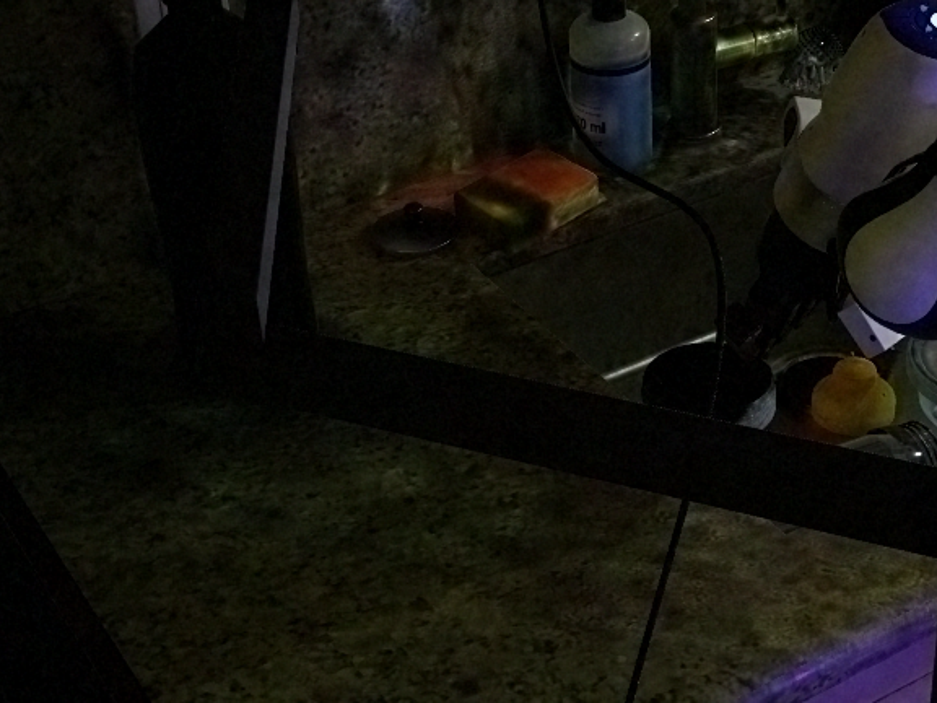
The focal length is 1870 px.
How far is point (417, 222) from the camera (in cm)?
142.2
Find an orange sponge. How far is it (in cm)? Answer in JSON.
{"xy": [550, 189], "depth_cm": 143.6}
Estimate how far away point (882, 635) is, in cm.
106.7
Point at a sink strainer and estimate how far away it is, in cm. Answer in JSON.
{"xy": [422, 231], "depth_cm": 141.5}
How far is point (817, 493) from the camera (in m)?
0.555
